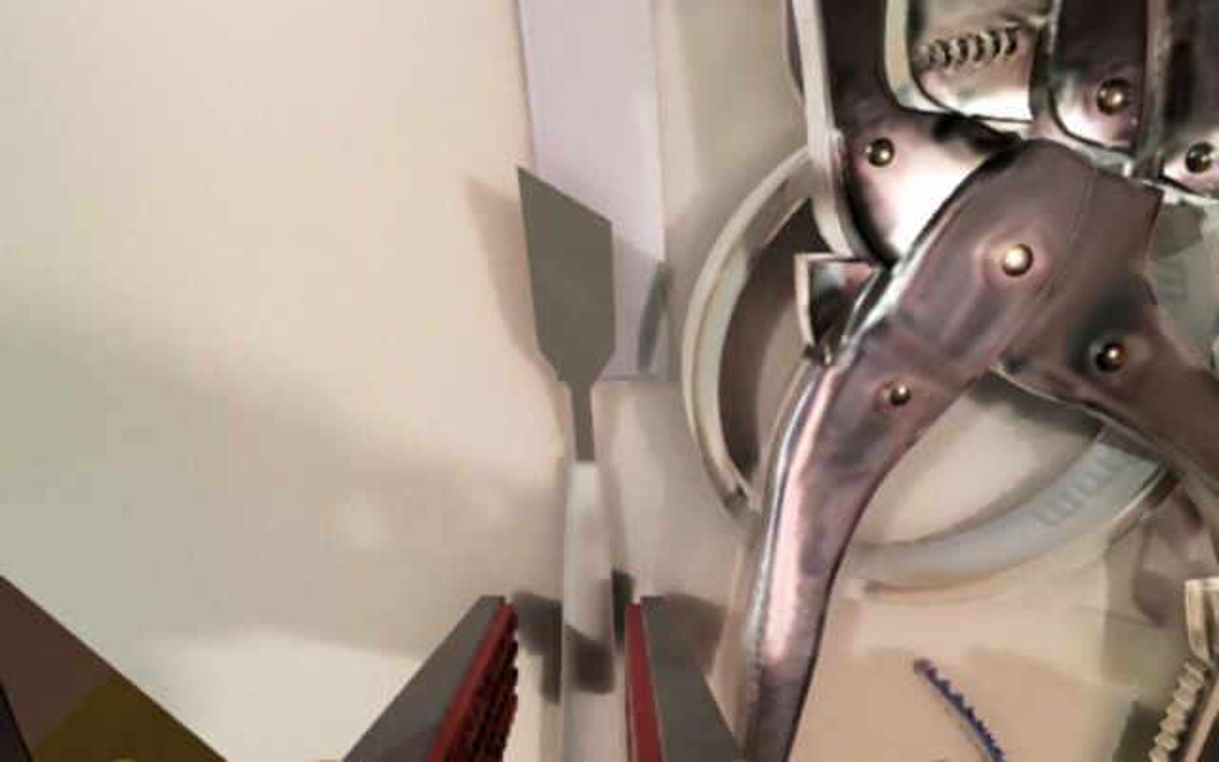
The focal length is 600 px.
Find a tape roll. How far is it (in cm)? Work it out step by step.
Pixel: (1069, 513)
Edges: (862, 601), (1162, 462)
Apparent size = √((1162 − 862)² + (601 − 462)²) = 331 px
Real size ≈ 5.6 cm
Distance = focal length × real size / apparent size = 600 × 5.6 / 331 = 10.2 cm
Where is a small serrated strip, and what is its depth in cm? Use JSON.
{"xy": [979, 736], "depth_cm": 13.4}
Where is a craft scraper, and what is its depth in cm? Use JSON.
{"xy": [578, 320], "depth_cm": 9.6}
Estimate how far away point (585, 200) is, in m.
0.100
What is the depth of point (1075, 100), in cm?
7.5
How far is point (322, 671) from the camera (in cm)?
13.2
